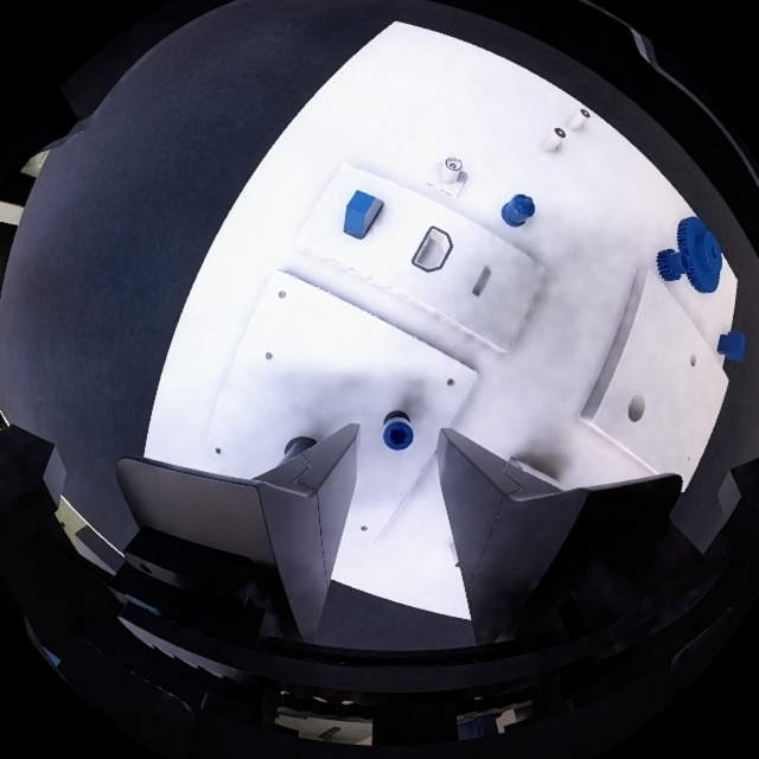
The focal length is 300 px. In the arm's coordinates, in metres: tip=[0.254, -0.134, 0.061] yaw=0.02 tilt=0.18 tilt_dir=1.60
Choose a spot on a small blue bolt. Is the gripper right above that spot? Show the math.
Small blue bolt: at (399, 427)
Where the gripper would land: (397, 428)
Error right in the image: about 0.001 m
Error up in the image: about 0.000 m
Image right, in the arm's axes = (cos(yaw), sin(yaw)) = (cos(0.02), sin(0.02)) = (1.000, 0.020)
Image up, in the arm's axes = (-sin(yaw), cos(yaw)) = (-0.020, 1.000)
Move = error right * image right + error up * image up = 0.001 * (1.000, 0.020) + 0.000 * (-0.020, 1.000) = (0.001, 0.000) m
Target = tip + move = (0.254, -0.134) + (0.001, 0.000) = (0.255, -0.134) m
Distance to move = sqrt(0.001^2 + 0.000^2) = 0.001 m
Lined up (within 0.02 m)? 0.001 < 0.02, so yes
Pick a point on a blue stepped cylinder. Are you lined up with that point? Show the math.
Blue stepped cylinder: at (521, 202)
Where the gripper would land: (397, 428)
Error right in the image: about 0.058 m
Error up in the image: about 0.110 m
Image right, in the arm's axes = (cos(yaw), sin(yaw)) = (cos(0.02), sin(0.02)) = (1.000, 0.020)
Image up, in the arm's axes = (-sin(yaw), cos(yaw)) = (-0.020, 1.000)
Move = error right * image right + error up * image up = 0.058 * (1.000, 0.020) + 0.110 * (-0.020, 1.000) = (0.056, 0.111) m
Target = tip + move = (0.254, -0.134) + (0.056, 0.111) = (0.310, -0.023) m
Distance to move = sqrt(0.056^2 + 0.111^2) = 0.124 m
Lined up (within 0.02 m)? 0.124 >= 0.02, so no
